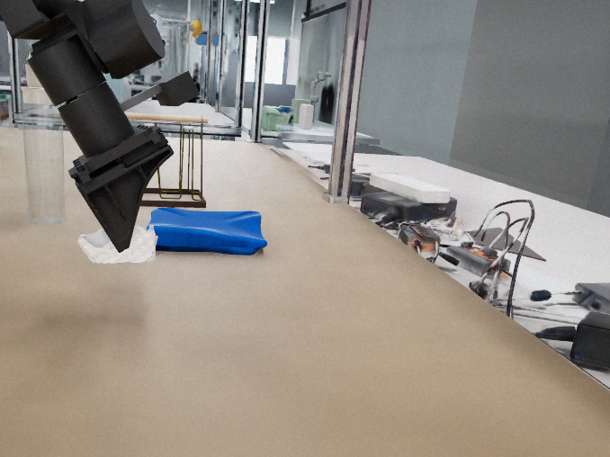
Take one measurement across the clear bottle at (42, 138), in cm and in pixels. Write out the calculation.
True span ≈ 21.5 cm
Opposite edges: (40, 89), (48, 226)
Apparent span = sqrt((48 - 40)^2 + (226 - 89)^2) = 137 px
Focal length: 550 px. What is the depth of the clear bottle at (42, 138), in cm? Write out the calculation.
Depth = focal length * true span / apparent span = 550 * 21.5 / 137 = 86.3 cm
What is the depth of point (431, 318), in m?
0.662
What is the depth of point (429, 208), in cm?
123.9
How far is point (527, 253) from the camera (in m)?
1.040
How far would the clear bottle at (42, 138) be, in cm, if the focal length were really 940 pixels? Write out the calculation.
Depth = focal length * true span / apparent span = 940 * 21.5 / 137 = 147.5 cm
